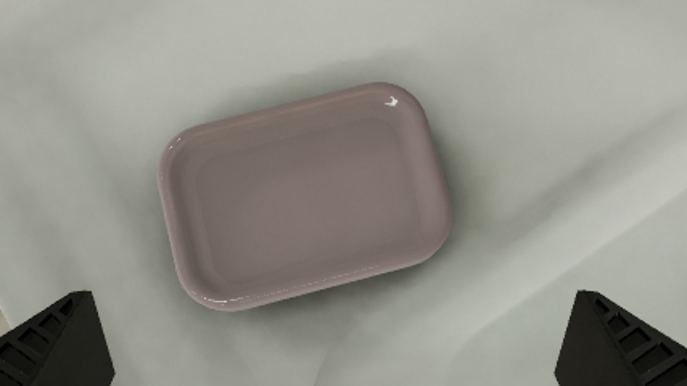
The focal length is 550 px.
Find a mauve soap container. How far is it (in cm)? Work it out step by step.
Pixel: (237, 214)
Edges: (167, 230), (440, 162)
Span in the image = sqrt((440 - 167)^2 + (230 - 162)^2) = 281 px
True span ≈ 9.7 cm
Distance = focal length * true span / span in the image = 550 * 9.7 / 281 = 19.0 cm
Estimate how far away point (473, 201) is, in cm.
22.7
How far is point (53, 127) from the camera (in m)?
0.223
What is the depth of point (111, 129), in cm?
22.9
